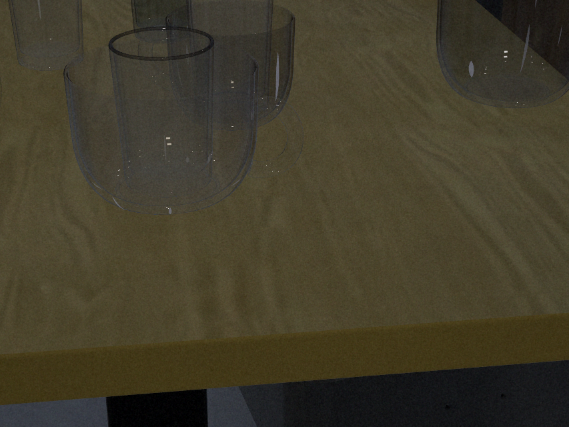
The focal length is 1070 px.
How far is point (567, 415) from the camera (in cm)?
146.4
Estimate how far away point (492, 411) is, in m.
1.42
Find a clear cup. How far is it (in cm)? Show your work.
Pixel: (185, 149)
Edge pixels: (71, 138), (294, 110)
Size in the image = √((294 − 71)² + (138 − 110)²) = 225 px
Actual size ≈ 11.4 cm
Depth = focal length × actual size / size in the image = 1070 × 11.4 / 225 = 54.2 cm
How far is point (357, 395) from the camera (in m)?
1.33
